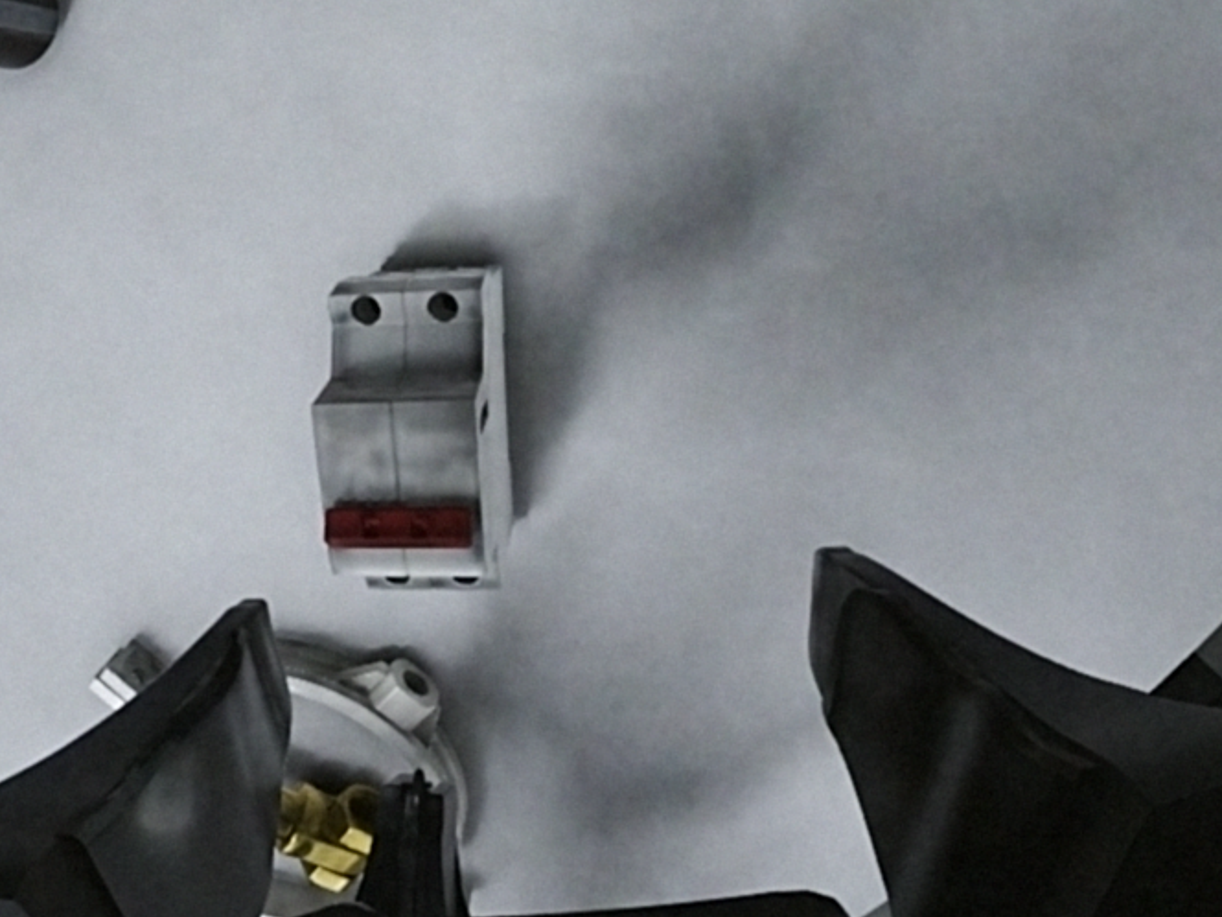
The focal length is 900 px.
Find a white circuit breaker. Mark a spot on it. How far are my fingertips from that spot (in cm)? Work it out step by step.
Where the fingertips would meet: at (548, 628), depth: about 12.6 cm
White circuit breaker: at (448, 523), depth: about 17.8 cm
Ahead = object depth - fingertip depth = 17.8 - 12.6 = 5.2 cm
Right of the fingertips: about -2.0 cm
Down from the fingertips: about -1.1 cm
Straight-line distance = sqrt(ahead^2 + right^2 + down^2) = sqrt(5.2^2 + (-2.0)^2 + (-1.1)^2) = 5.7 cm
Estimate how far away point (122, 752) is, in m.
0.08
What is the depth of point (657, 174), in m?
0.22
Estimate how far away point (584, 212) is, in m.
0.23
